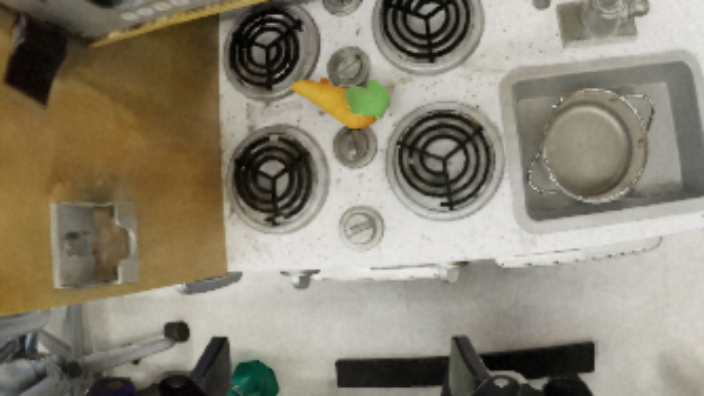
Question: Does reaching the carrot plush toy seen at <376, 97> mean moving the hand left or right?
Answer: right

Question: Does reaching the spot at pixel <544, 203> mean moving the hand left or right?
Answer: right

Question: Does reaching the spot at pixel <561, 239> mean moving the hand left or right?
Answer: right

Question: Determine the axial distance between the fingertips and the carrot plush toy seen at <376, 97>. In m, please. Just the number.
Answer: 0.346

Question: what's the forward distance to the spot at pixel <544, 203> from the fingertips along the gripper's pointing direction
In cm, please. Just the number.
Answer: 37.4

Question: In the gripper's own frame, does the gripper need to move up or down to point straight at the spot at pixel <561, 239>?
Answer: down

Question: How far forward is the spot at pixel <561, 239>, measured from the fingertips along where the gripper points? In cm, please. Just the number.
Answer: 30.3

